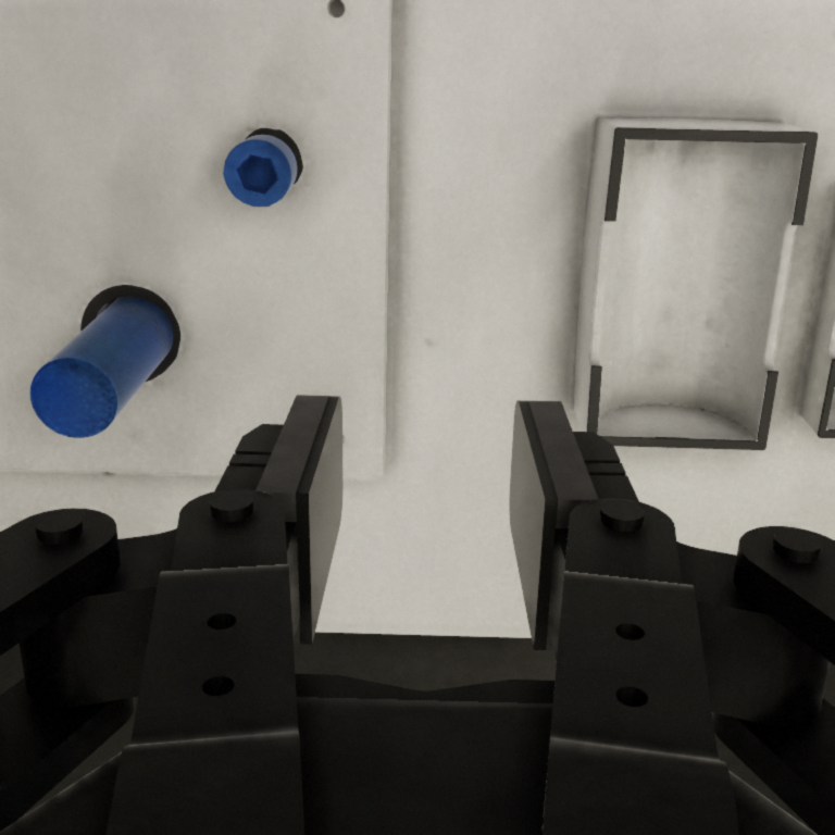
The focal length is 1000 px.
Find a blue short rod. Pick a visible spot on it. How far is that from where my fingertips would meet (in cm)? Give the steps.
Where the fingertips would meet: at (426, 471), depth ≈ 15.5 cm
Blue short rod: at (58, 391), depth ≈ 18.2 cm
Ahead = object depth − fingertip depth = 18.2 − 15.5 = 2.7 cm
Right of the fingertips ≈ -6.6 cm
Down from the fingertips ≈ -1.3 cm
Total distance = √(ahead² + right² + down²) = √(2.7² + (-6.6)² + (-1.3)²) = 7.2 cm
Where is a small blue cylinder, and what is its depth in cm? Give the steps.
Position in the image: (260, 184)
Edge pixels: (234, 196), (286, 144)
Size in the image = √((286 − 234)² + (196 − 144)²) = 74 px
Real size ≈ 1.4 cm
Distance = focal length × real size ÷ size in the image = 1000 × 1.4 ÷ 74 = 18.9 cm
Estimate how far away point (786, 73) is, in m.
0.207
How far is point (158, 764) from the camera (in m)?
0.067
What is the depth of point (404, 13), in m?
0.203
